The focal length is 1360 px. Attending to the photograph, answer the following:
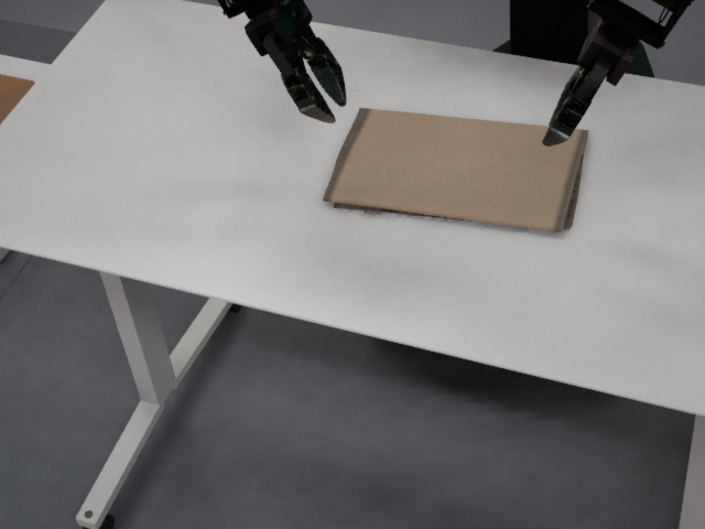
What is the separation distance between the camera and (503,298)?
174.6cm

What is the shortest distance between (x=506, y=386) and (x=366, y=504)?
0.374 metres

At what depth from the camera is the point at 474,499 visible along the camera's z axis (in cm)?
247.3

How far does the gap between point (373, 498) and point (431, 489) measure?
0.106 m

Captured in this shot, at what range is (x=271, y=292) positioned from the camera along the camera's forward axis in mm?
1790

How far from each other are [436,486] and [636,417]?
0.405 meters

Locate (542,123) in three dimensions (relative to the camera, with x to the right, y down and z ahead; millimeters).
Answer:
(276, -204, 1976)

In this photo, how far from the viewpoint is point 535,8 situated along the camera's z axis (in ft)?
8.184

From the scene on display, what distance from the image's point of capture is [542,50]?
2.556 metres

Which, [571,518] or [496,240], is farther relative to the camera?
[571,518]

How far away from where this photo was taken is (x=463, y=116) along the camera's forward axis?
2004mm

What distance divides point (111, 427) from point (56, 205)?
821 millimetres

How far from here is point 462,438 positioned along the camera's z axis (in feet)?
8.428

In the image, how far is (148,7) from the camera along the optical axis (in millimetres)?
2272

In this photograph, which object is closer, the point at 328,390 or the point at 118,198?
the point at 118,198

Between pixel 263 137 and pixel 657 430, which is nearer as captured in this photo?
pixel 263 137

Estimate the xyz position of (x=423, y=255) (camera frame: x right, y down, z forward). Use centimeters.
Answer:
(9.5, -1.2, 181.2)
